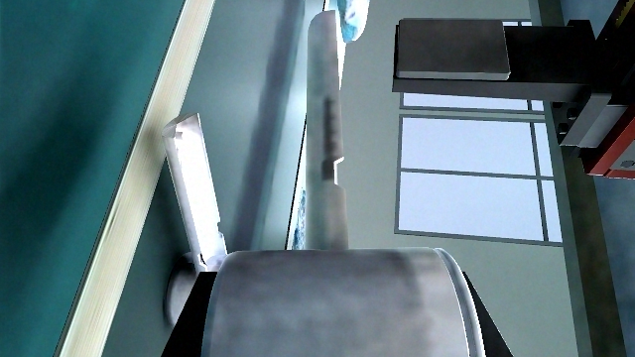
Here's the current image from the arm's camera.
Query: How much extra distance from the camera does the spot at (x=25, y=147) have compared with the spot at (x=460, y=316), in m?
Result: 0.077
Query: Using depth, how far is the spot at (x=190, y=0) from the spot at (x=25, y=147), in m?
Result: 0.171
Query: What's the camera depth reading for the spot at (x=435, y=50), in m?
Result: 0.147
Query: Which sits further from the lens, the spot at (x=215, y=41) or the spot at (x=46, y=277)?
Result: spot at (x=215, y=41)
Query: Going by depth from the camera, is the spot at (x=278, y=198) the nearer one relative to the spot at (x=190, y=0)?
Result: no
